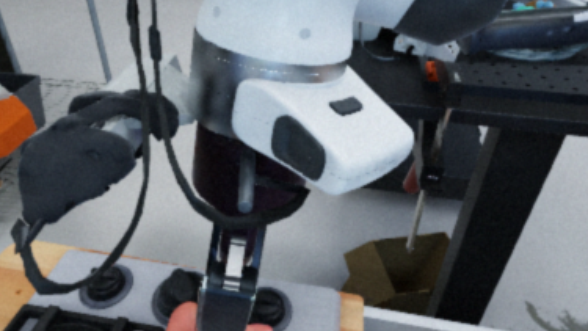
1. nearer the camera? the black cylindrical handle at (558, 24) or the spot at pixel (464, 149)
The black cylindrical handle at (558, 24).
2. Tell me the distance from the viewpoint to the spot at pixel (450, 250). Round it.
0.73 m.
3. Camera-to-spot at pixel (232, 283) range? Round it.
0.24 m.
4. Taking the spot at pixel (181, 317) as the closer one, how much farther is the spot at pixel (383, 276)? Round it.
0.64 m.
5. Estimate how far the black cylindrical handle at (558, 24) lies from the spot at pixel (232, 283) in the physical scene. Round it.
0.49 m.
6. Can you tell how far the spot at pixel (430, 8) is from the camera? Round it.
0.24 m.
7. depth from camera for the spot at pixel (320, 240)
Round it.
1.24 m.
